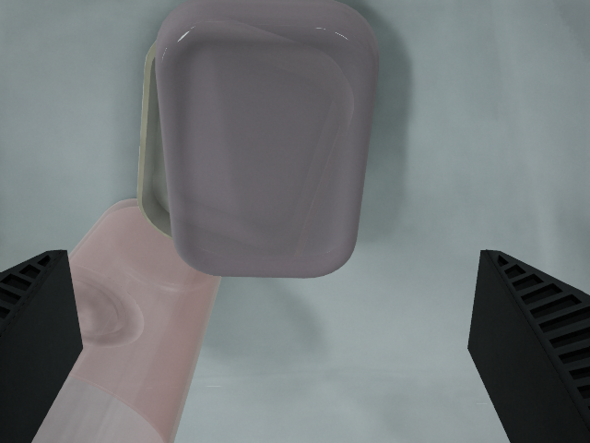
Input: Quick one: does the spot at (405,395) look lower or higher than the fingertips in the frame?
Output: The spot at (405,395) is lower in the frame.
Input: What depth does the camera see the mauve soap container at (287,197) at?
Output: Roughly 217 millimetres from the viewpoint.
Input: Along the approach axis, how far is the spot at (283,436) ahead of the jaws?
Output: Roughly 109 millimetres.
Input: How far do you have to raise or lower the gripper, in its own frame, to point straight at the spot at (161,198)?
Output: The gripper's vertical error to the spot at (161,198), expressed in its own frame, is 23 millimetres down.
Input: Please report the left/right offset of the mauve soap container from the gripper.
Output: Best guess: 2 millimetres to the right.
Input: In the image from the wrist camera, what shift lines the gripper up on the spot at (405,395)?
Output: Shift it 60 millimetres to the right and 132 millimetres down.
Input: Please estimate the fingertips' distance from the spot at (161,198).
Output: The fingertips are 114 millimetres from the spot at (161,198).
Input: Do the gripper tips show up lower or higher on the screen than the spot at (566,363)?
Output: In the image, the gripper tips appear higher than the spot at (566,363).
